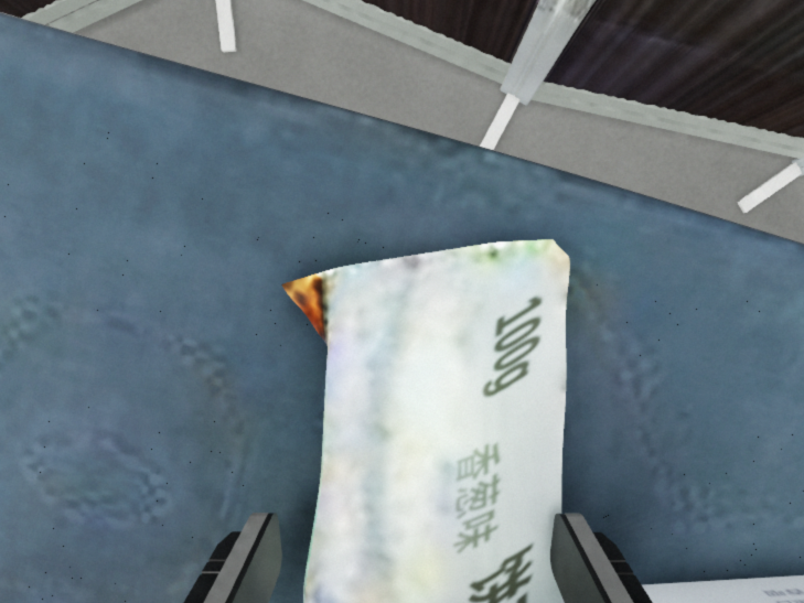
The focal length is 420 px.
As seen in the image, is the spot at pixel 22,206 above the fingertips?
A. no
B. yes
B
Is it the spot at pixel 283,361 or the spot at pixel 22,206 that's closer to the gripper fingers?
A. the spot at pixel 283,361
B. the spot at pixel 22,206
A
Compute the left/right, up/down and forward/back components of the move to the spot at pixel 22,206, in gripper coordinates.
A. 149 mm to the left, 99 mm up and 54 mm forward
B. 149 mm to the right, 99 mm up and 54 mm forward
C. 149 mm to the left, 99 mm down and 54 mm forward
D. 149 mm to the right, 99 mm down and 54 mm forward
A
